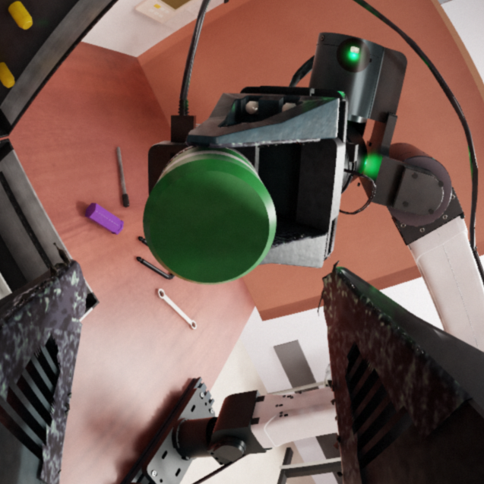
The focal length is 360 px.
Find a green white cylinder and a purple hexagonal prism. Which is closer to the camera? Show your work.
Green white cylinder: at (228, 232), depth ≈ 11.6 cm
Purple hexagonal prism: at (115, 228), depth ≈ 57.1 cm
Compare the depths: 11.6 < 57.1
Answer: green white cylinder
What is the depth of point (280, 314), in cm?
98.2
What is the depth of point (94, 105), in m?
0.673
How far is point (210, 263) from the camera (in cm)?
11.9
